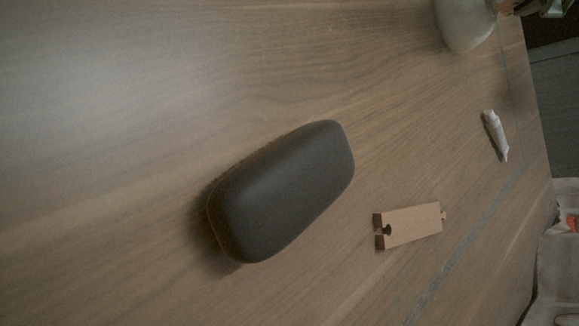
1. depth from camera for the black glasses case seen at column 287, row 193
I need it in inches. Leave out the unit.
12.6
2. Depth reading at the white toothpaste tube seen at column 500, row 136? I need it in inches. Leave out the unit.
31.2
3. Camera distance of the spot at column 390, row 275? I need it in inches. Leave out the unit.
19.6
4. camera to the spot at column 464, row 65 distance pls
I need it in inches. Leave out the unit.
29.4
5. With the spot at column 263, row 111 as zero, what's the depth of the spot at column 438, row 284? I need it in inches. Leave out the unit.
8.2
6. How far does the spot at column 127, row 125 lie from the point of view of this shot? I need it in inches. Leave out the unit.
11.1
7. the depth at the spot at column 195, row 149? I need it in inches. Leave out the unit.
12.5
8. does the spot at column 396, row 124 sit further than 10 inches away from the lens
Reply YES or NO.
YES.
